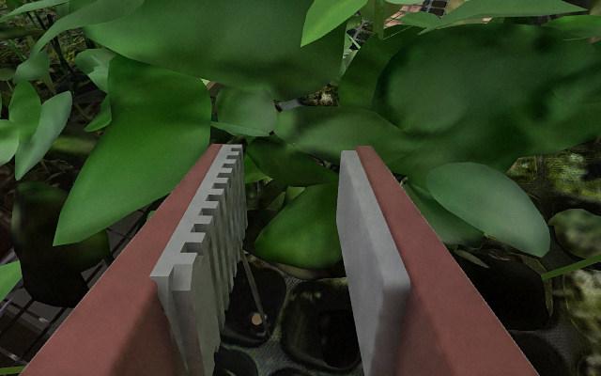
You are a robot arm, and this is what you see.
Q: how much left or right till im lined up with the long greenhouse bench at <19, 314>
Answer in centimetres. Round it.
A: Left 17 cm.
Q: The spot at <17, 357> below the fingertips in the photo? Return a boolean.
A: True.
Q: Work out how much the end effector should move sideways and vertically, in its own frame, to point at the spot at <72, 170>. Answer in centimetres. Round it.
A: Left 15 cm; down 6 cm.
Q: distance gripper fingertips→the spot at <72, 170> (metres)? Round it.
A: 0.21 m.
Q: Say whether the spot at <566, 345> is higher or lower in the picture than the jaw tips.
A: Lower.
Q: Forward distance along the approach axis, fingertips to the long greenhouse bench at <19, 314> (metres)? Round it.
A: 0.08 m.
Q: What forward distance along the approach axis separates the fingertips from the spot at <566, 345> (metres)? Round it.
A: 0.03 m.
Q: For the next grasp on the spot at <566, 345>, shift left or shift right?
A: Right.
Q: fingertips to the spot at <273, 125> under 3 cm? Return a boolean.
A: True
